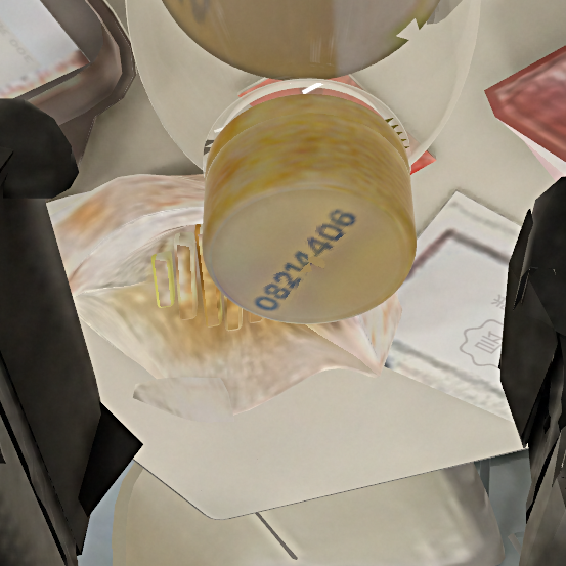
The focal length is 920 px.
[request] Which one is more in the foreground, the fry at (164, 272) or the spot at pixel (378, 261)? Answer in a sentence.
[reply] When the fry at (164, 272) and the spot at pixel (378, 261) are compared by distance to the camera, the closer is the spot at pixel (378, 261).
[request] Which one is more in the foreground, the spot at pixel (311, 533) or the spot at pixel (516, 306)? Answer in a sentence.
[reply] When the spot at pixel (311, 533) and the spot at pixel (516, 306) are compared by distance to the camera, the closer is the spot at pixel (516, 306).
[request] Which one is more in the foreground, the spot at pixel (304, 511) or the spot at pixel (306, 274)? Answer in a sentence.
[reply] When the spot at pixel (304, 511) and the spot at pixel (306, 274) are compared by distance to the camera, the closer is the spot at pixel (306, 274).
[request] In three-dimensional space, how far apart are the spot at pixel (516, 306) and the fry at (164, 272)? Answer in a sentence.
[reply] The spot at pixel (516, 306) and the fry at (164, 272) are 322 mm apart.
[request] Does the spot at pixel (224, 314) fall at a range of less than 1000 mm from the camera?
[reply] yes
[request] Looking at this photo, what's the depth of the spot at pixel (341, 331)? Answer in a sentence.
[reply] The distance from the camera to the spot at pixel (341, 331) is 416 mm.
